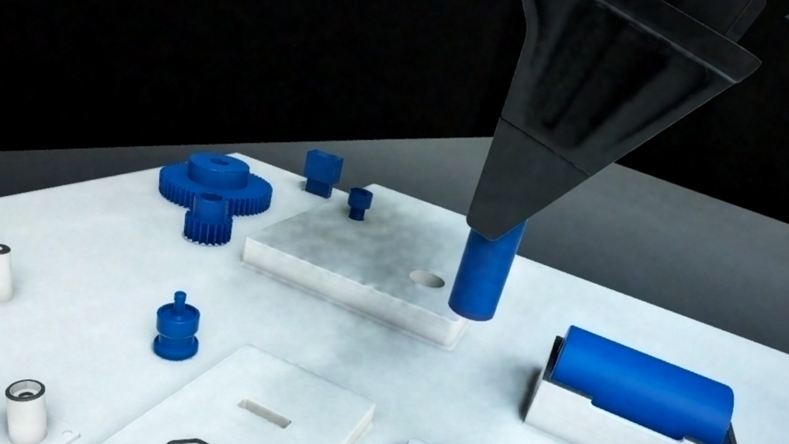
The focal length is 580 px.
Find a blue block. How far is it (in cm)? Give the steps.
Pixel: (323, 181)
Edges: (314, 194), (327, 153)
Span in the image = √((327 - 314)² + (194 - 153)²) = 43 px
Real span ≈ 2.8 cm
Distance = focal length · real span / span in the image = 580 · 2.8 / 43 = 37.8 cm
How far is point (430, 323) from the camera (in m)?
0.24
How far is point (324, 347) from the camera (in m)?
0.22
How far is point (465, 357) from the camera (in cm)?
24.1
